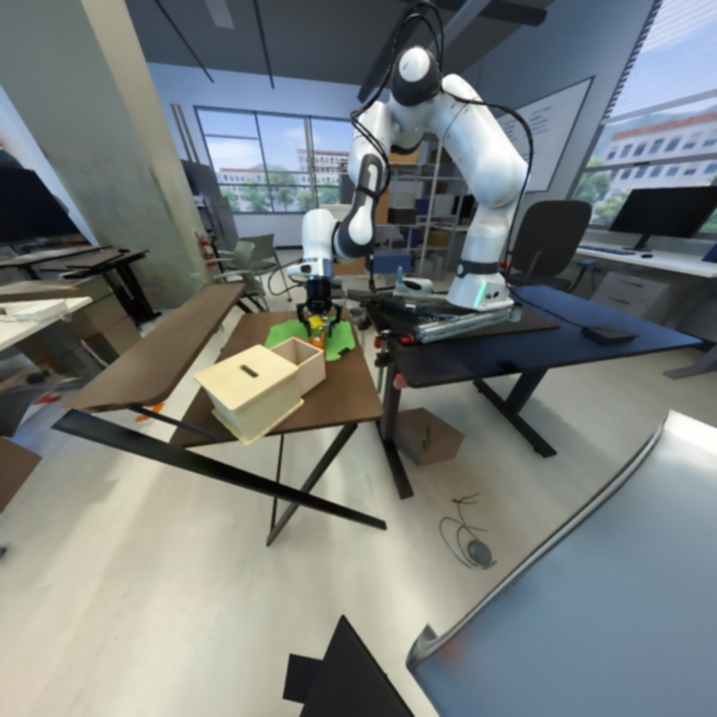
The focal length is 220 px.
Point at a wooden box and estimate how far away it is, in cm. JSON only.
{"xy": [252, 397], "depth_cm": 38.7}
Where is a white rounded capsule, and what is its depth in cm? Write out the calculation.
Pixel: (422, 285)
Endpoints: (397, 279), (432, 284)
Apparent size = sqrt((432 - 397)^2 + (284 - 279)^2) = 35 px
Real size: about 14.8 cm
Depth = focal length * real size / apparent size = 220 * 14.8 / 35 = 93.0 cm
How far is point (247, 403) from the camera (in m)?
0.383
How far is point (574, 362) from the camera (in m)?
0.618
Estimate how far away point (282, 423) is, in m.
0.475
